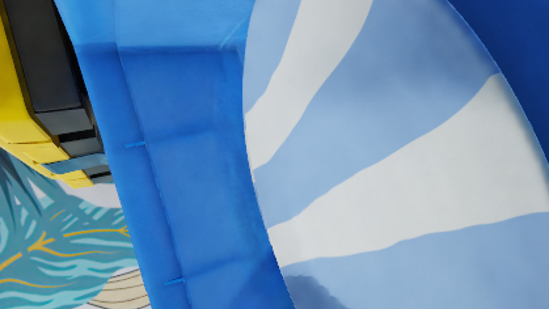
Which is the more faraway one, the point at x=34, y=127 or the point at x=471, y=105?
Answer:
The point at x=34, y=127 is further away.
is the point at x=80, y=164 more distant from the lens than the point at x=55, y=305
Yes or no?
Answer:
no
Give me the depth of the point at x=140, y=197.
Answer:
10.2 inches or so.
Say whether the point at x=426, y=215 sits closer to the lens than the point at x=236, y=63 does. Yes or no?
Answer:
yes
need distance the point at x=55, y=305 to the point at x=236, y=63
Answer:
It's about 22.1 inches.
